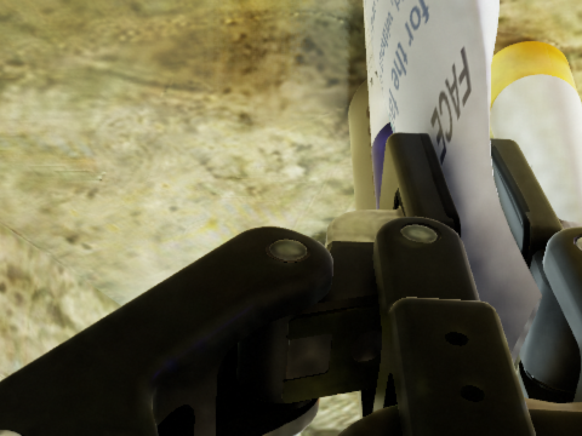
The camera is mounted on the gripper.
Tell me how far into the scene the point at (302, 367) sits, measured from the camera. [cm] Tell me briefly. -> Maybe 12.3 centimeters.
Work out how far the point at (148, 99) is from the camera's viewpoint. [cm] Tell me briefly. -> It's roughly 39.8 centimeters from the lens.
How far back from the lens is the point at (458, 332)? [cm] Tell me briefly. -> The depth is 9.9 centimeters.
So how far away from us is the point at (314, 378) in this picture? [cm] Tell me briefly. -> Estimated at 12.4 centimeters.
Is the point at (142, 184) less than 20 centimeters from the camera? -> no
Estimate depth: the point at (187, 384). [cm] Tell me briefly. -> The camera is 10.3 centimeters from the point at (187, 384).
